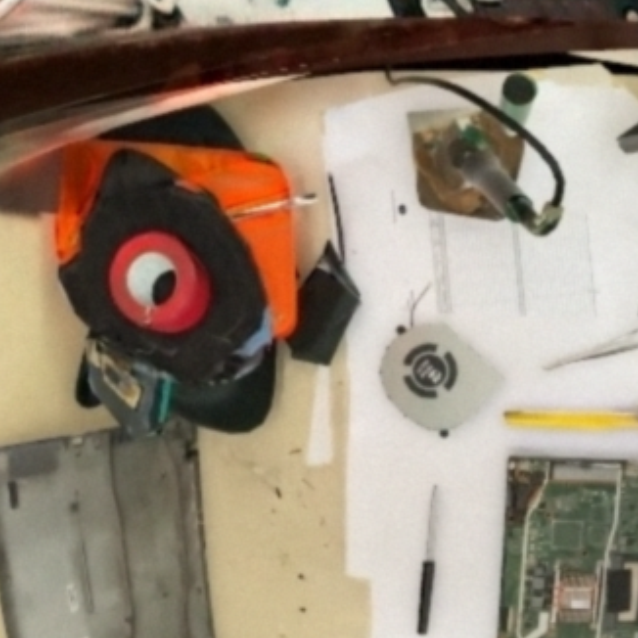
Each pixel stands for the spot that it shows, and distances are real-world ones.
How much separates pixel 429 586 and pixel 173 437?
0.26 m

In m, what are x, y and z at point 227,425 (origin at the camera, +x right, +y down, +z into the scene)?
(-0.078, 0.089, 0.581)

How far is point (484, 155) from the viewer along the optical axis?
457 millimetres

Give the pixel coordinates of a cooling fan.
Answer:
(423,368)

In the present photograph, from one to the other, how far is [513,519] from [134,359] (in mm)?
325

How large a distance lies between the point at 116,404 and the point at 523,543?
34.0 cm

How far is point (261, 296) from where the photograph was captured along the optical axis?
49.8 centimetres

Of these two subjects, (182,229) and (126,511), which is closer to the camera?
(182,229)

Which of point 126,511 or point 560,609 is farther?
point 126,511

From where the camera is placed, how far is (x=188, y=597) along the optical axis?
0.62 meters

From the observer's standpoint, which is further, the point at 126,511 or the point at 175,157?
the point at 126,511

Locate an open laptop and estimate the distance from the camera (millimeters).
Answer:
(578,627), 522 millimeters

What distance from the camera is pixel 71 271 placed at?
545mm

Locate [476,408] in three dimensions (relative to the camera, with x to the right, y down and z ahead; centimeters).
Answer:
(12.7, 7.4, 55.5)

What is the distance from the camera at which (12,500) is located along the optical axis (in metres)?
0.49

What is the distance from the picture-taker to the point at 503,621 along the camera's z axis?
1.781 ft

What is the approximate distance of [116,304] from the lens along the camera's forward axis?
51.5 centimetres

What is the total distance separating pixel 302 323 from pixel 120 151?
8.07 inches

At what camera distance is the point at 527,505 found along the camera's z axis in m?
0.53
